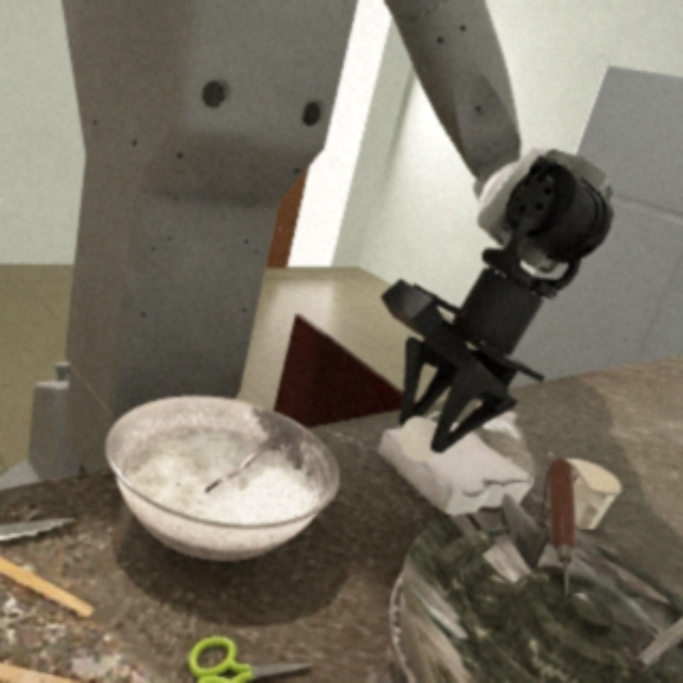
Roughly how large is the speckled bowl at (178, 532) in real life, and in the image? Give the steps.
True span ≈ 17.2 cm
Edge pixels: (117, 479), (338, 479)
Apparent span = 338 - 117 = 221 px
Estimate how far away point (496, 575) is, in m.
0.505
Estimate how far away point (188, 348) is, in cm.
83.3
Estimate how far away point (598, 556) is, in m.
0.525
